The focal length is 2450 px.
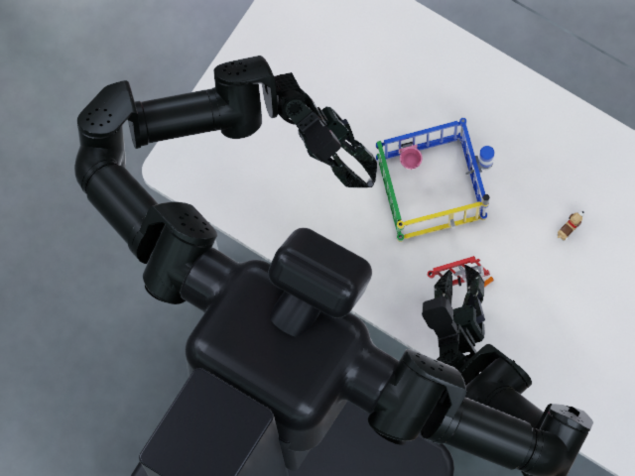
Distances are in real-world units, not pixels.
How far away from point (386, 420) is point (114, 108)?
74.0 centimetres

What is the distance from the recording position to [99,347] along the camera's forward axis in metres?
5.502

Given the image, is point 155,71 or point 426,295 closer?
point 426,295

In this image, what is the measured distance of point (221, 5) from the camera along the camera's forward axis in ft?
18.729

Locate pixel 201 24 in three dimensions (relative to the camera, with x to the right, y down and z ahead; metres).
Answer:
(-0.269, -0.497, 5.698)

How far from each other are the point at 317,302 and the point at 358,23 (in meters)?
1.076

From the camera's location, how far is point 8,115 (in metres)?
5.649

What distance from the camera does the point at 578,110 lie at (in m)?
4.790

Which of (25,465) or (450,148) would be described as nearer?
(450,148)

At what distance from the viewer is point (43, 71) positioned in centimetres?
567.5

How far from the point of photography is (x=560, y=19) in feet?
18.643

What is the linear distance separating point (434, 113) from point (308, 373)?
0.995m

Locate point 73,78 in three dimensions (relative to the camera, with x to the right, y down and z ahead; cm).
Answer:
(-56.4, -36.9, 566.9)

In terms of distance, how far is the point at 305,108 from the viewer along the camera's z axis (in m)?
4.312

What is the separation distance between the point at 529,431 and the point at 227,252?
5.341 feet

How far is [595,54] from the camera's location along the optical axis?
5658mm

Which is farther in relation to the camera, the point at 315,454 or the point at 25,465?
the point at 25,465
